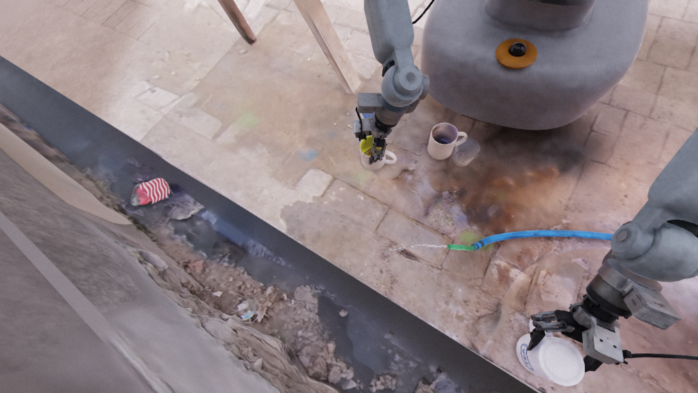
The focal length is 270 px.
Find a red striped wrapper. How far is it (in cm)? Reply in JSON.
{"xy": [149, 196], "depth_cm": 141.8}
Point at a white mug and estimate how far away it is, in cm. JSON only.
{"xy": [553, 351], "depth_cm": 55.0}
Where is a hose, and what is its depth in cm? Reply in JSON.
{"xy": [520, 235], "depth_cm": 77.4}
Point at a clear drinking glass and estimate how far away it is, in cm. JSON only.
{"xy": [468, 151], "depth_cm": 89.7}
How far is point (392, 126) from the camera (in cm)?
73.3
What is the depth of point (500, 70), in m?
0.702
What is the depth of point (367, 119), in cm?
77.4
